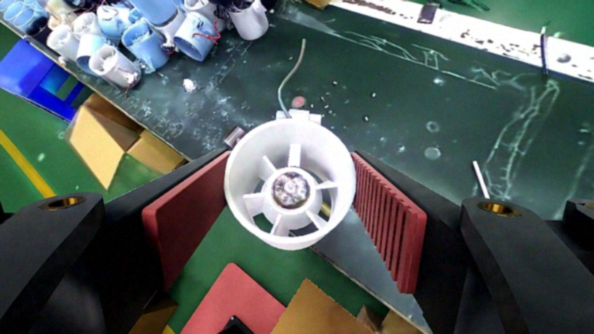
Let me know the depth of the spot at (531, 175). Report lengths in millimetres.
It's 279 mm away.
When you look at this photo, can you tell me which of the two, the white plastic housing seen at (294, 144) or the spot at (353, 132), is positioned farther away from the camera that took it?
The spot at (353, 132) sits farther back.
Compare the depth of the spot at (443, 47) and the light blue housing seen at (189, 45). Which is farther?
The light blue housing seen at (189, 45) is more distant.
So how far away from us is the spot at (511, 151) in this picture? Report lengths in millimetres.
Around 292 mm.
Guess how far the spot at (394, 159) is from the lens. Report lengths in millimetres.
Looks like 318 mm.
Is the spot at (182, 66) farther from the camera than the spot at (497, 272)? (yes/no)
Yes
